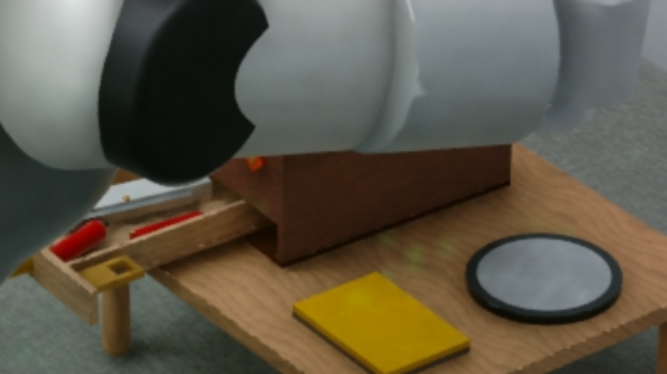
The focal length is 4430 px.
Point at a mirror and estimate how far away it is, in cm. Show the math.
Location: (557, 272)
Edges: (464, 279), (622, 279)
Apparent size = 622 - 464 = 158 px
True size ≈ 7.2 cm
Distance = focal length × true size / apparent size = 4430 × 7.2 / 158 = 201.9 cm
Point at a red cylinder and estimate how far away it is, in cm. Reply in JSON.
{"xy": [77, 243], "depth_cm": 203.5}
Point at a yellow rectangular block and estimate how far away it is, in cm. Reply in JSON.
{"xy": [376, 332], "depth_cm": 198.7}
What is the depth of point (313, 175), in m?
2.025
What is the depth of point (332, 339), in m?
1.988
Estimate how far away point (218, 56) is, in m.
1.612
